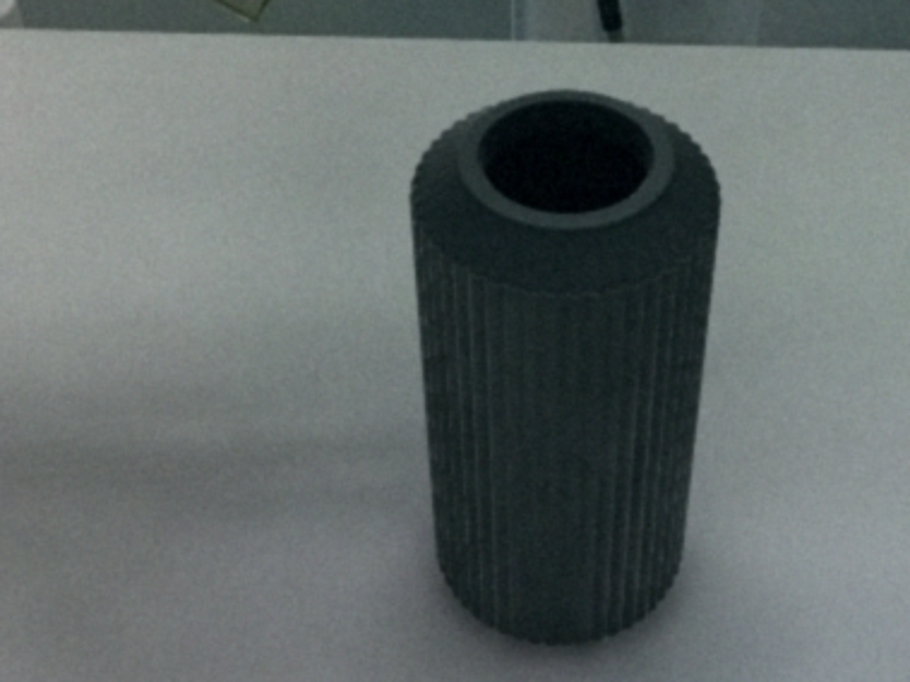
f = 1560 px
check: width of the dark grey vase < 1.8 in?
No.

